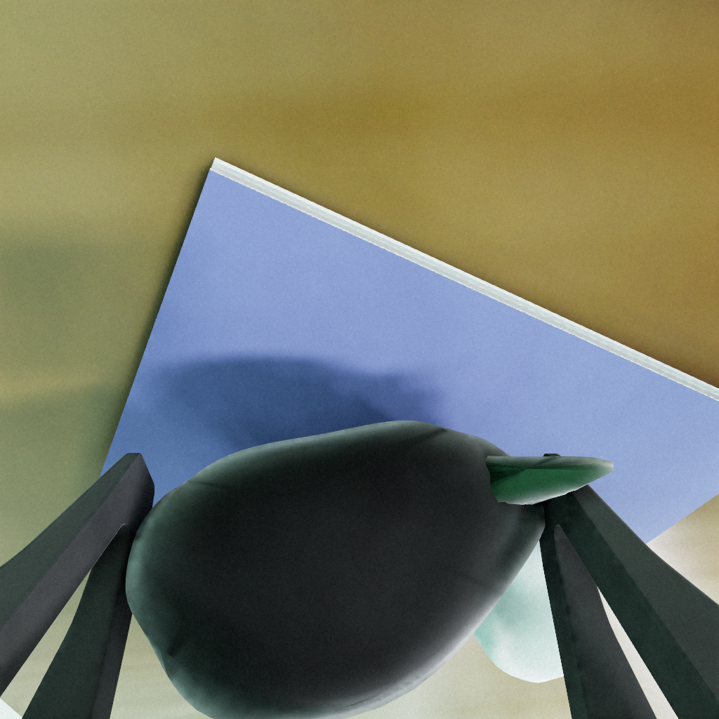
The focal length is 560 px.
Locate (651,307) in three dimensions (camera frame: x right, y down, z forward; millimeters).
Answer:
(87, -16, 167)

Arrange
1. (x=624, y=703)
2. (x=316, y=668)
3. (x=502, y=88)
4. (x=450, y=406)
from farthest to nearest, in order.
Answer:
(x=450, y=406) → (x=502, y=88) → (x=624, y=703) → (x=316, y=668)

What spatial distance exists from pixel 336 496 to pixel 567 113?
0.339 feet

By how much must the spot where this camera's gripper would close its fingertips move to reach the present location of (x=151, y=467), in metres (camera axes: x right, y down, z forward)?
(-0.066, 0.011, 0.058)

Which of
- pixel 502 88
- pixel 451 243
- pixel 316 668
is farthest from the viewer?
pixel 451 243

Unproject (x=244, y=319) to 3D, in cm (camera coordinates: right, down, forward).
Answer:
(-3.1, -1.1, 15.0)

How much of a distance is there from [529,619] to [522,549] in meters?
0.092

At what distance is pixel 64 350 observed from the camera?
16.4cm

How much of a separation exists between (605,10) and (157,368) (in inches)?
5.48

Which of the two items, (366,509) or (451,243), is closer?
(366,509)

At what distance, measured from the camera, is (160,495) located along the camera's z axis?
197mm

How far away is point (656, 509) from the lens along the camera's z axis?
0.217m

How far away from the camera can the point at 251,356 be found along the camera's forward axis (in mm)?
158

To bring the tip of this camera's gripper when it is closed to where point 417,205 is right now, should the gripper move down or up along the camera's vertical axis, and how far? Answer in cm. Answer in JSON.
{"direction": "up", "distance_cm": 6.4}

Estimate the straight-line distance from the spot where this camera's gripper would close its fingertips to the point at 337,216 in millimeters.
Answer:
62

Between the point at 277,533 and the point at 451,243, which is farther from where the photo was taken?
the point at 451,243

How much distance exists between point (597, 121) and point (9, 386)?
180mm

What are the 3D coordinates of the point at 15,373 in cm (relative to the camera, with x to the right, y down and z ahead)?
(-10.4, 0.4, 16.9)

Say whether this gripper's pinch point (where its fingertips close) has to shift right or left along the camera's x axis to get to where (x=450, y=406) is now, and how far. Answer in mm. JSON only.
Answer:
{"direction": "right", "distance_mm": 32}

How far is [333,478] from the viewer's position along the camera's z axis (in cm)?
9.0

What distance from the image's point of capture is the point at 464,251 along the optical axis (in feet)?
0.496

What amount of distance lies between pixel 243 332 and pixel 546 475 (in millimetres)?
88

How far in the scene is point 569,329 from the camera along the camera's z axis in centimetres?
16.3

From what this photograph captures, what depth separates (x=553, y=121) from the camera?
0.429ft

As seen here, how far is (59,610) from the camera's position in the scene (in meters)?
0.092

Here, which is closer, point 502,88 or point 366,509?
point 366,509

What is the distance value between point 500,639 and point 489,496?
0.116 metres
